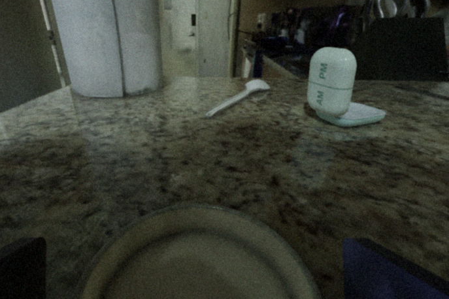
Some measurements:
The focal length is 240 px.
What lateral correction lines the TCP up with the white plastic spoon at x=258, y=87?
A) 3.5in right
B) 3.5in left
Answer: A
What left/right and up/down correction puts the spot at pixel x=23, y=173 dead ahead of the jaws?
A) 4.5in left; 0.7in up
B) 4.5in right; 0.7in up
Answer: A
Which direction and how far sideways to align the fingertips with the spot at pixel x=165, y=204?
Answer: 0.7in left
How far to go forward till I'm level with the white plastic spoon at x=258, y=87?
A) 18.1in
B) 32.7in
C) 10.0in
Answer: C
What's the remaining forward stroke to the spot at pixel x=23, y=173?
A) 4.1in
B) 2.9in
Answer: B
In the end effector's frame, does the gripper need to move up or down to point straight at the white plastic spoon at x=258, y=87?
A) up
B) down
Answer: A
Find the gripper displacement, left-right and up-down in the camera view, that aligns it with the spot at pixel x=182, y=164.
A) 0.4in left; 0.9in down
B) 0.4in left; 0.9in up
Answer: B
